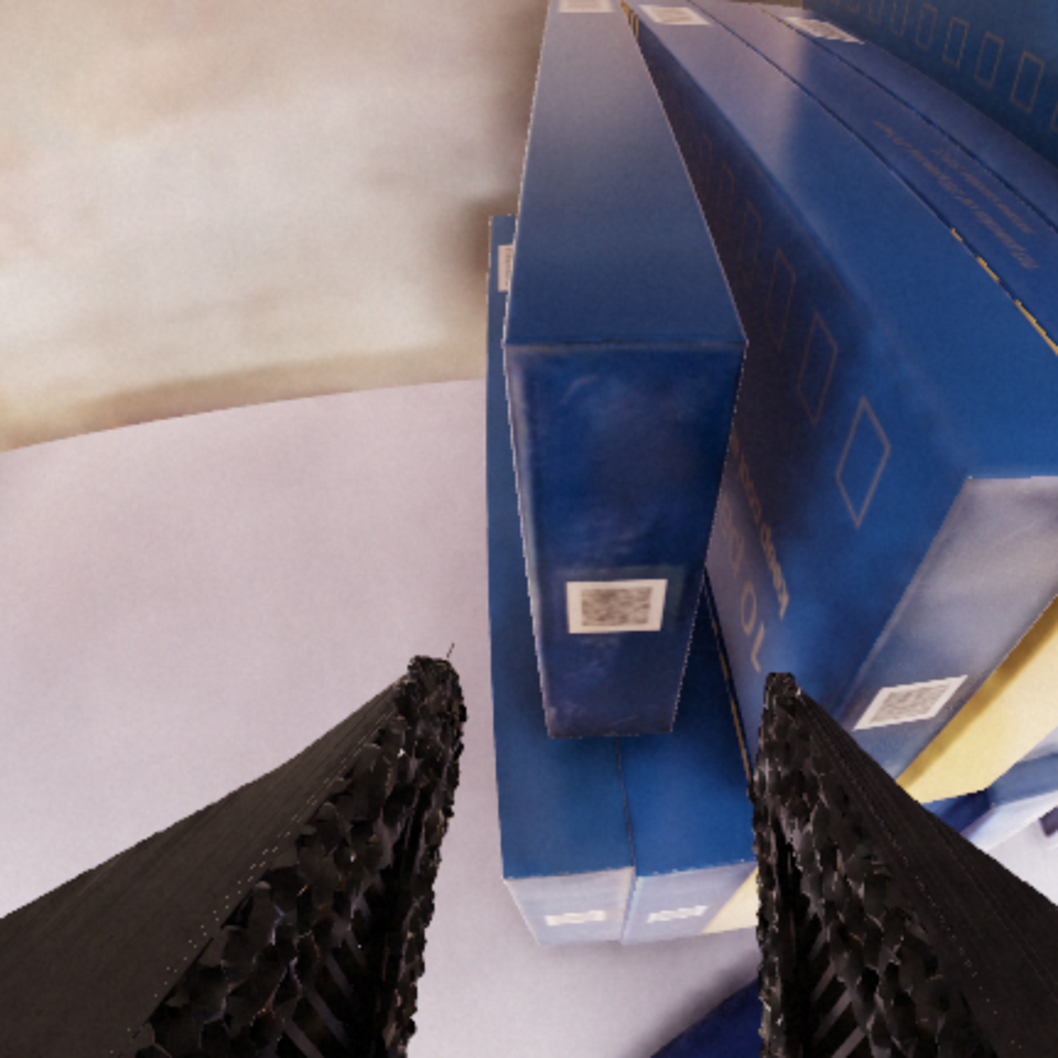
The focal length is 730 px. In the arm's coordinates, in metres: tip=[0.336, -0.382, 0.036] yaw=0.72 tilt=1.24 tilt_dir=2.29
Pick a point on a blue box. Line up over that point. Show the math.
Blue box: pixel (634, 470)
Where the gripper would land: (603, 820)
Offset right in the picture ≈ 0.002 m
Offset up in the picture ≈ 0.019 m
Picture right, in the arm's axes = (cos(yaw), sin(yaw)) = (cos(0.72), sin(0.72)) = (0.752, 0.659)
Picture up, in the arm's axes = (-sin(yaw), cos(yaw)) = (-0.659, 0.752)
Move = offset right · picture right + offset up · picture up = 0.002 · (0.752, 0.659) + 0.019 · (-0.659, 0.752) = (-0.011, 0.016) m
New position = tip + move = (0.336, -0.382) + (-0.011, 0.016) = (0.325, -0.366) m
Length of the move = √((-0.011)² + 0.016²) = 0.019 m
Lined up to begin with (within 0.02 m)? 0.019 < 0.02, so yes
